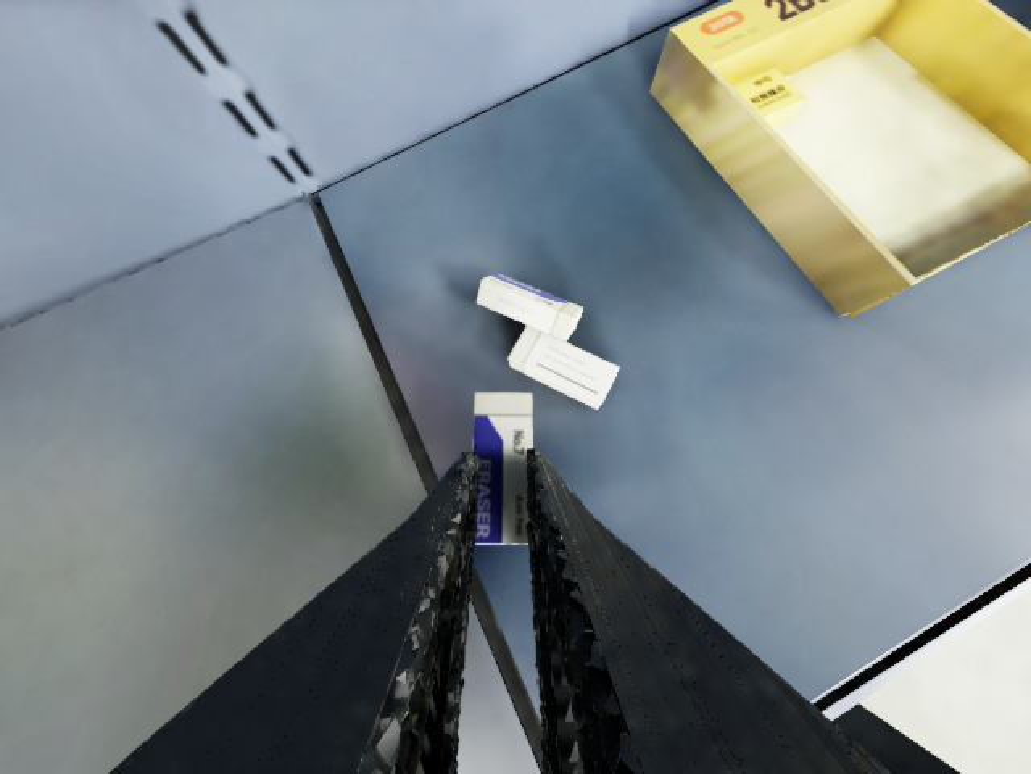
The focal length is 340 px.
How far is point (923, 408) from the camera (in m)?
0.136
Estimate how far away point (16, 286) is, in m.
0.162
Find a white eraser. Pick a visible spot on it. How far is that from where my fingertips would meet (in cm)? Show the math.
Where the fingertips would meet: at (501, 470), depth ≈ 9.9 cm
White eraser: at (527, 305), depth ≈ 13.8 cm
Forward = object depth - fingertip depth = 13.8 - 9.9 = 3.9 cm
Right of the fingertips ≈ 0.9 cm
Down from the fingertips ≈ -5.6 cm
Total distance = sqrt(forward^2 + right^2 + down^2) = sqrt(3.9^2 + 0.9^2 + (-5.6)^2) = 6.9 cm
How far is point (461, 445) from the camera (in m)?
0.143
